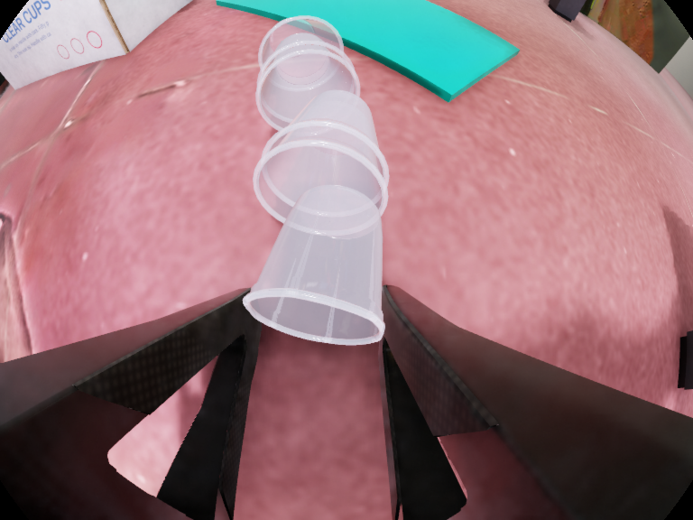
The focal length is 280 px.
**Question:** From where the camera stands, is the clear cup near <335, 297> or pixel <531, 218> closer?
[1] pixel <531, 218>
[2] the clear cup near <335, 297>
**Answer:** 2

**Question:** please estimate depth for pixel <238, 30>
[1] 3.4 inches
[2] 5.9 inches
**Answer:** 2

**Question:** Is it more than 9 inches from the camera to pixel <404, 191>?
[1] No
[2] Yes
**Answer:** 1

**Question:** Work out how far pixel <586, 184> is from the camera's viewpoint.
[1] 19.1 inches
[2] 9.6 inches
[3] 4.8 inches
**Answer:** 3

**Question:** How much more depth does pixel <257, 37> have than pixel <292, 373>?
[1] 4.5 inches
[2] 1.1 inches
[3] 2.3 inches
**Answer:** 3

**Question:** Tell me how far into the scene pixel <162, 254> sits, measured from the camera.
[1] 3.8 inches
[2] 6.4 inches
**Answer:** 1

